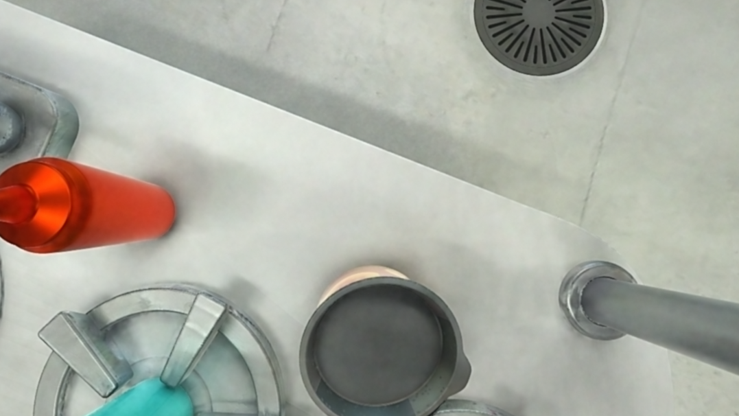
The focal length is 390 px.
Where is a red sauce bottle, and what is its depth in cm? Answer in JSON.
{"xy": [42, 188], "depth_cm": 13.4}
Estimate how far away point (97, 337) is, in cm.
20.1
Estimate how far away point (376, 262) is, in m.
0.219
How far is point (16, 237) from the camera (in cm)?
13.4
